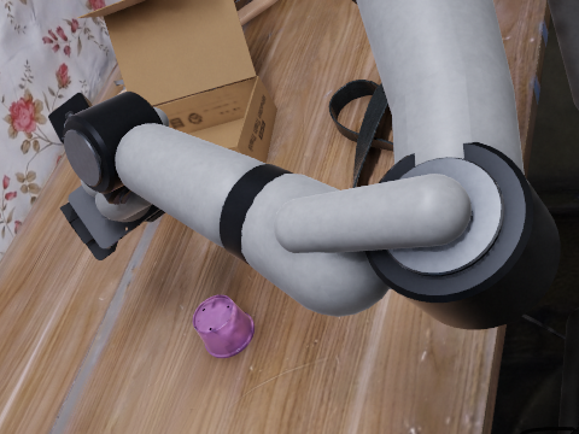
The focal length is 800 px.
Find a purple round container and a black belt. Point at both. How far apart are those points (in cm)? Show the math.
Purple round container: at (216, 327), depth ~ 83.5 cm
Black belt: at (334, 107), depth ~ 102.9 cm
Gap across the image ~ 29.9 cm
Depth gap = 102.9 - 83.5 = 19.4 cm
Total distance = sqrt(gap across the image**2 + depth gap**2) = sqrt(29.9**2 + 19.4**2) = 35.6 cm
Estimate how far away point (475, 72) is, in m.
0.427
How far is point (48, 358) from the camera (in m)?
0.994
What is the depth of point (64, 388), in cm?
94.3
